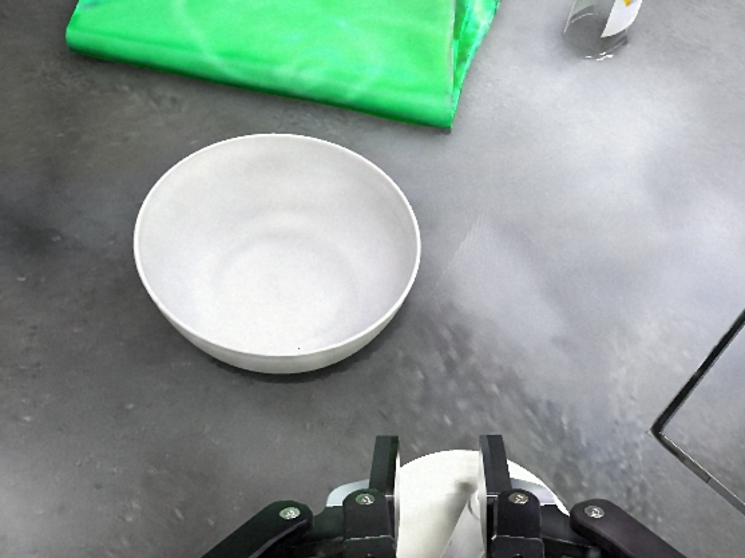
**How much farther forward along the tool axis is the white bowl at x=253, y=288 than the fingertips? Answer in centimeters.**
24.3 centimeters along the approach axis.

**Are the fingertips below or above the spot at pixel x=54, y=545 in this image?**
The fingertips appear above the spot at pixel x=54, y=545 in the image.

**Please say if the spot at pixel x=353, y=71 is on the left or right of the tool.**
Pretty sure it's left.

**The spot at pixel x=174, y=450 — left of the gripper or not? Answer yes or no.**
yes

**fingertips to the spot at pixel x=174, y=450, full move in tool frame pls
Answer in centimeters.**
The gripper should go 15.4 centimeters left, 8.0 centimeters down and 15.9 centimeters forward.

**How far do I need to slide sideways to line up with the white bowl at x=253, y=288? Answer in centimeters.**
12.2 centimeters left or so.

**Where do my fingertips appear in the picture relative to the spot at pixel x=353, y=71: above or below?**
In the picture, the fingertips are below the spot at pixel x=353, y=71.

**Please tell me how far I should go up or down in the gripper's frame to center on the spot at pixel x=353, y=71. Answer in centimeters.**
Shift 14.6 centimeters up.

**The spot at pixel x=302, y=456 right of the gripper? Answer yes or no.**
no

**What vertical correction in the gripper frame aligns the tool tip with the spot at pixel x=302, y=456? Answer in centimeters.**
The TCP, moving up or down in the tool frame to center on the spot at pixel x=302, y=456, needs to go 8.9 centimeters down.

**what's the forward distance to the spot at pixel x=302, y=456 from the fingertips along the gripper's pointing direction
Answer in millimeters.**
The spot at pixel x=302, y=456 is 167 millimeters ahead.

